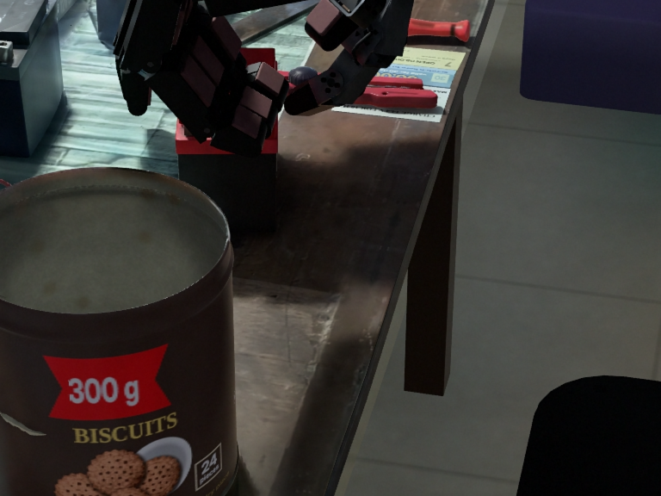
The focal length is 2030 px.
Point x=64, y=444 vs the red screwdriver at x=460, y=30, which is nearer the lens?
point x=64, y=444
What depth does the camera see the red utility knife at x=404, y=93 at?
1.6 metres
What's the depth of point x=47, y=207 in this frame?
1.2 metres
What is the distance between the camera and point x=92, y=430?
1.1 metres
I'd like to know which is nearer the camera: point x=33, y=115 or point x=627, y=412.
point x=33, y=115
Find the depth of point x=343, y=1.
1.4 metres
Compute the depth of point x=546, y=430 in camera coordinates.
1.8 metres
